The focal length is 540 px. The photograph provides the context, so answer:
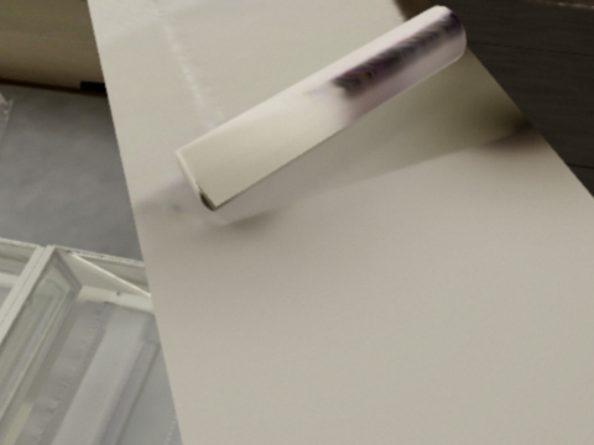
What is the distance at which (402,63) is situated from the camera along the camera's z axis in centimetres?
43.9

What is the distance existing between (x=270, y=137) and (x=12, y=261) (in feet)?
1.614

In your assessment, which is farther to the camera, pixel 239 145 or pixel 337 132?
pixel 337 132

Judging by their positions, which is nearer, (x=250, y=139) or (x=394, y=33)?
(x=250, y=139)

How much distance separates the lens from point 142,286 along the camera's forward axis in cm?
70.0

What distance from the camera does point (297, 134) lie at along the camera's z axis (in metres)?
0.403

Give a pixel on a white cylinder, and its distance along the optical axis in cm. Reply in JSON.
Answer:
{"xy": [269, 131], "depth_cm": 39.4}

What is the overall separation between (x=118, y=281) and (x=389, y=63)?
45.5 centimetres

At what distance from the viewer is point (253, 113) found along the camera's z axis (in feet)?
1.317

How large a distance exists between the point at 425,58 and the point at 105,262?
0.443 metres

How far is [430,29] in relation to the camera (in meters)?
0.452

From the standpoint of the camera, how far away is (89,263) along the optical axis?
681 mm

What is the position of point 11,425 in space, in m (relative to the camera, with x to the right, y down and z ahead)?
(-0.330, 0.235, 0.640)

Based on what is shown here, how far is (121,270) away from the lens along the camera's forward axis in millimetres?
675

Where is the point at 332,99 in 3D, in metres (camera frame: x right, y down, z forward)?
(0.027, -0.094, 0.413)

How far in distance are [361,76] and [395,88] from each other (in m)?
0.035

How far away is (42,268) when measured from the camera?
644mm

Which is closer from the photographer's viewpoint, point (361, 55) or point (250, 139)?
point (250, 139)
